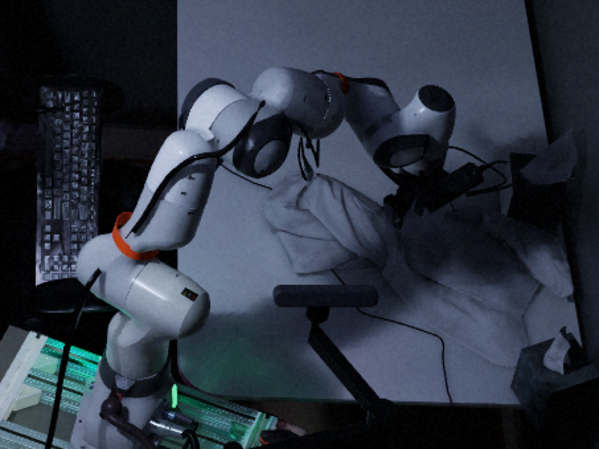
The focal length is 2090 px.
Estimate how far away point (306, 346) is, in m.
4.048
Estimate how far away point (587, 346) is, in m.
4.106
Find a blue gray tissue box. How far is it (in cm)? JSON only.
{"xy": [550, 403], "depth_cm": 388.9}
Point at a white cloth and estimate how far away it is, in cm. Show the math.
Pixel: (337, 216)
Edges: (275, 186), (531, 301)
Size in the image = √((531 - 275)² + (301 - 186)²) = 281 px
True size ≈ 56.5 cm
Distance = focal length × true size / size in the image = 2090 × 56.5 / 281 = 420.2 cm
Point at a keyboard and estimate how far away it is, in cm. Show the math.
Pixel: (61, 143)
Edges: (35, 185), (101, 186)
Size in the image = √((101 - 35)² + (186 - 185)²) = 66 px
True size ≈ 14.1 cm
Distance = focal length × true size / size in the image = 2090 × 14.1 / 66 = 446.5 cm
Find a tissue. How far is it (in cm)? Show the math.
Pixel: (546, 166)
Edges: (534, 183), (576, 151)
Size in the image = √((576 - 534)² + (183 - 151)²) = 53 px
True size ≈ 10.6 cm
Distance = focal length × true size / size in the image = 2090 × 10.6 / 53 = 418.0 cm
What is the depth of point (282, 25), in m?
4.652
